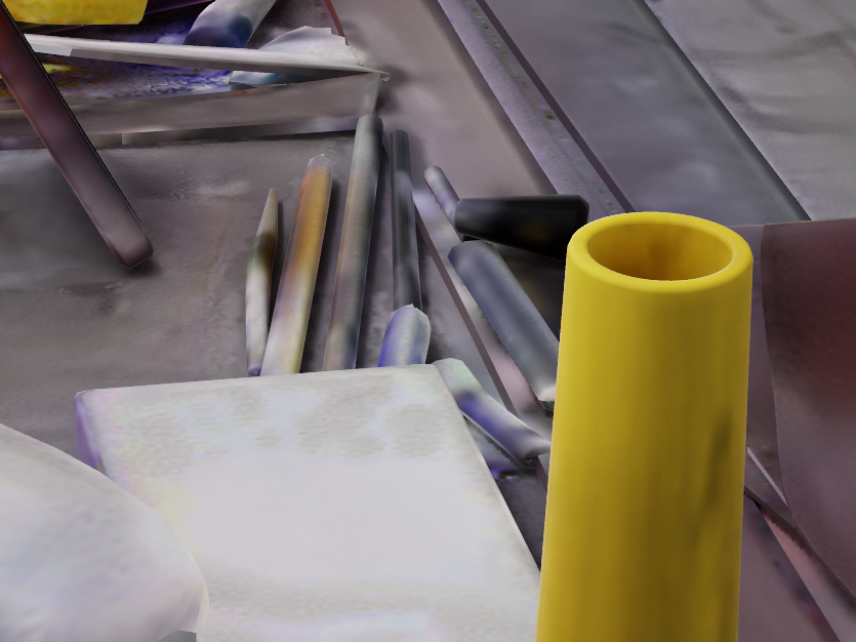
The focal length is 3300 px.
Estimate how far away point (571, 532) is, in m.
0.48
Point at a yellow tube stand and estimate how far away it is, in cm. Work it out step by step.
Location: (680, 334)
Edges: (552, 425), (746, 433)
Apparent span = √((746 - 552)² + (433 - 425)²) = 194 px
Physical span ≈ 2.8 cm
Depth = focal length · physical span / apparent span = 3300 · 2.8 / 194 = 47.6 cm
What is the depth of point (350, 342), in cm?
69.2
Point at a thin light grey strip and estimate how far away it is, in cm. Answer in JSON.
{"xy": [318, 68], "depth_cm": 82.1}
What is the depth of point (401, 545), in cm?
59.5
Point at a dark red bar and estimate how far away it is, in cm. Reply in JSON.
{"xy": [44, 104], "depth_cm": 71.2}
